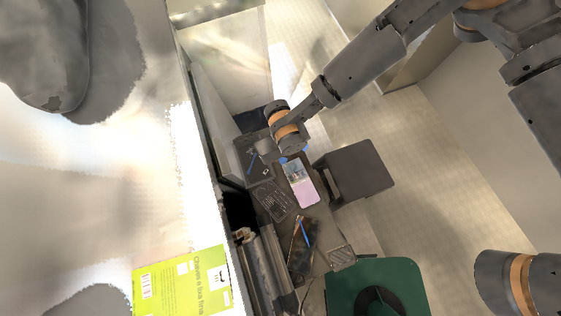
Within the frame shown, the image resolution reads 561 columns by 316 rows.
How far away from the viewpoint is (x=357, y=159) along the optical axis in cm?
93.1

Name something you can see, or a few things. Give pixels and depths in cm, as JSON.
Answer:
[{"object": "dark rectangular slab", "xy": [302, 257], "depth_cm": 54.6}, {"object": "compartment tray", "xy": [260, 196], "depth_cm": 61.5}, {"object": "green card", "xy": [196, 274], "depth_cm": 34.1}, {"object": "dark brown stool", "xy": [350, 167], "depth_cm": 92.1}, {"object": "shallow rectangular tray", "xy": [244, 167], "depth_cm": 65.0}]

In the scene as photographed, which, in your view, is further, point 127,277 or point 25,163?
point 25,163

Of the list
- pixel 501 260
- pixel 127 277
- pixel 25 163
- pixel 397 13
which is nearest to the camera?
pixel 397 13

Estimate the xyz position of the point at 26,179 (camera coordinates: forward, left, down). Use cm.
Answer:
(43.4, 62.4, 5.3)

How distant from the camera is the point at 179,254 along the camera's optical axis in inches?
14.06

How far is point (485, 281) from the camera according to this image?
0.228m

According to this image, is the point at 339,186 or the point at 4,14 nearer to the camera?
the point at 4,14

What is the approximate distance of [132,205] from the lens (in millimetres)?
394

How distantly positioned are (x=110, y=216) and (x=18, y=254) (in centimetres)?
20.9

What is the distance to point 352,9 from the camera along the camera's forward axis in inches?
56.58

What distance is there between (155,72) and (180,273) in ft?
1.683

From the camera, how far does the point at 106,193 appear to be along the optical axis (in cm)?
40.7

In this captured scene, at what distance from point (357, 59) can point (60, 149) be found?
2.306 ft

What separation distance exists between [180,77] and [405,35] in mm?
510

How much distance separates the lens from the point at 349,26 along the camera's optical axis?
5.048ft

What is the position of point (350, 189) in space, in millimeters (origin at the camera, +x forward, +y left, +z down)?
(886, -354, 159)

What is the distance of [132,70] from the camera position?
506mm
